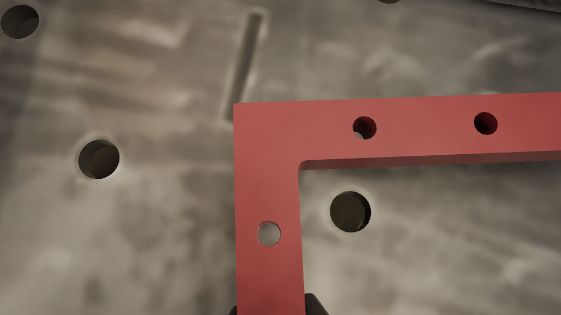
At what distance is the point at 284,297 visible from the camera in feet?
0.301

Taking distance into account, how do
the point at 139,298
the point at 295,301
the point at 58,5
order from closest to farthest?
the point at 295,301 < the point at 139,298 < the point at 58,5

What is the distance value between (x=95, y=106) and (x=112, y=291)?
7.2 cm

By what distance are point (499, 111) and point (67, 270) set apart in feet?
0.499

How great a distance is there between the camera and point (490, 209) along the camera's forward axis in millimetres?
151

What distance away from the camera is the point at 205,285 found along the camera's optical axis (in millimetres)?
143

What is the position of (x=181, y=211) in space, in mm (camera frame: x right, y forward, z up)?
(-38, 149, -21)

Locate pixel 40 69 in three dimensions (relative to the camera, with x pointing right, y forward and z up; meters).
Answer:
(-0.098, 0.160, 0.036)

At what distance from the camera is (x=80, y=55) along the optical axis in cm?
16.1

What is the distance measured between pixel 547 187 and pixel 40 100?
20.5 centimetres

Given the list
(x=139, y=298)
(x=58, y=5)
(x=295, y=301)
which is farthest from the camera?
(x=58, y=5)

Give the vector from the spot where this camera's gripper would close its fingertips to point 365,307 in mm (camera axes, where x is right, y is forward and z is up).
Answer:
(33, 33, -10)

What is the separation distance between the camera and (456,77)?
0.534 ft

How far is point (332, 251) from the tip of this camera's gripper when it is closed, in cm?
4.4

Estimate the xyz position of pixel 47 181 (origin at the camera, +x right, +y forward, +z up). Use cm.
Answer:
(-9.0, 15.0, -0.9)

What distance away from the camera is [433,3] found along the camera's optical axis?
0.170 metres

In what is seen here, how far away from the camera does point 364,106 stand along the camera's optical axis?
4.02 inches

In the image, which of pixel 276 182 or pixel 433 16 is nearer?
pixel 276 182

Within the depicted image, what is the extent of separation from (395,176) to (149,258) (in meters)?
0.099

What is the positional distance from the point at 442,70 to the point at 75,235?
160mm

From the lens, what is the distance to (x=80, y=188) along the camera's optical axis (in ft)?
0.491

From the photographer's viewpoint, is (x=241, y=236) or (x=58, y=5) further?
(x=58, y=5)

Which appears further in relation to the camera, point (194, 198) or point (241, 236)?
point (194, 198)

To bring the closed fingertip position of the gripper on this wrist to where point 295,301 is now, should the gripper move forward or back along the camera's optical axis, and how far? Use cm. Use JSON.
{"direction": "back", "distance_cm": 1.8}

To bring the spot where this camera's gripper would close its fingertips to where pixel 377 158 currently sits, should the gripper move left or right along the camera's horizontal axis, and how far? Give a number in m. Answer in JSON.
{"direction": "right", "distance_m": 0.027}

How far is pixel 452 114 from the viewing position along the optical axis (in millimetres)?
102

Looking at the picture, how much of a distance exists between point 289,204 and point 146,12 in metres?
0.118
